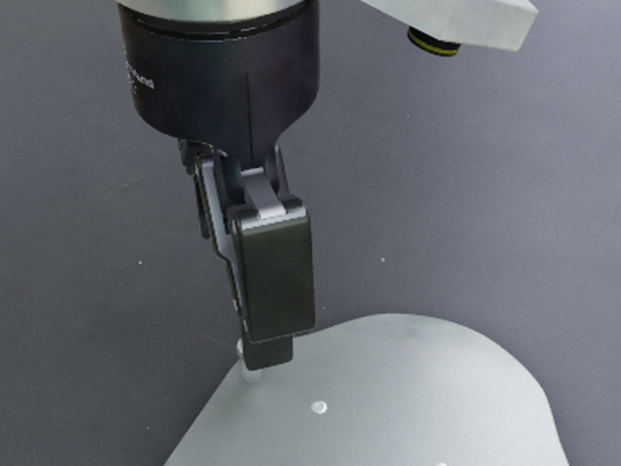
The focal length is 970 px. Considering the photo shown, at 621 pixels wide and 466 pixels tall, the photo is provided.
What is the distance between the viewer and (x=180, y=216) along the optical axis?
2.076ft

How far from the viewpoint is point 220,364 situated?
21.19 inches

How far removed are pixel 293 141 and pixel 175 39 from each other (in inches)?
14.27

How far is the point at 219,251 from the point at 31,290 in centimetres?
23.8

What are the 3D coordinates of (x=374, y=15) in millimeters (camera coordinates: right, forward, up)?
(54, 822, 185)

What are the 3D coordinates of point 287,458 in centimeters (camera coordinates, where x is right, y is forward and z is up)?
(-1.1, 46.9, -11.0)

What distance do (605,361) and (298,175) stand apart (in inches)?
9.38

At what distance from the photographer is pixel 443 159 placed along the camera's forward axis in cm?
67.3

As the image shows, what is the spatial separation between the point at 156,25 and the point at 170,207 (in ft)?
1.034

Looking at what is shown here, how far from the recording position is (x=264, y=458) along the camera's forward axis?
469 mm

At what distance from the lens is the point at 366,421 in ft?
1.591

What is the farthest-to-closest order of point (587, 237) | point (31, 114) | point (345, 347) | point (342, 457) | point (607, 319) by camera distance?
1. point (31, 114)
2. point (587, 237)
3. point (607, 319)
4. point (345, 347)
5. point (342, 457)

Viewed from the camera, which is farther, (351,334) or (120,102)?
(120,102)

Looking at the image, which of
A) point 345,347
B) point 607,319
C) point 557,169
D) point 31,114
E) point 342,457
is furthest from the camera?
point 31,114

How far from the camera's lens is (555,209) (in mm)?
633

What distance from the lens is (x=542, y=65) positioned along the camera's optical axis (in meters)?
0.760

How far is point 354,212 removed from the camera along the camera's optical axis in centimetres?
63.3

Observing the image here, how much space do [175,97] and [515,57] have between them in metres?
0.479

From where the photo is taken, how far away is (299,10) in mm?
338

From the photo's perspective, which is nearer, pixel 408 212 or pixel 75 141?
pixel 408 212

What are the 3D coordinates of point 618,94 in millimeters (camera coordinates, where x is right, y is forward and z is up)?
(229, 728, 103)

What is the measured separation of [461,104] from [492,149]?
0.190 feet

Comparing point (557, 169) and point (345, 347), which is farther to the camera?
point (557, 169)
